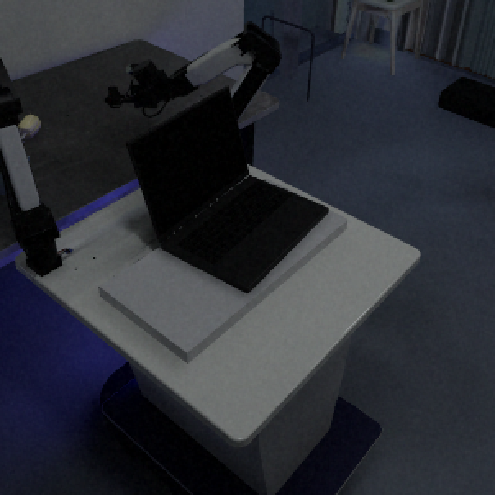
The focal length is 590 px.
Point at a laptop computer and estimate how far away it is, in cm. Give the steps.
Position in the image: (256, 240)
Edge pixels: (159, 123), (275, 265)
Size in pixels = sqrt((275 - 159)^2 + (265 - 123)^2) = 183 px
Actual size: about 41.1 cm
Depth = focal length * actual size / size in pixels = 590 * 41.1 / 183 = 132.5 cm
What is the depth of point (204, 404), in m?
1.09
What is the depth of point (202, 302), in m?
1.25
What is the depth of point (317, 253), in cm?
143.5
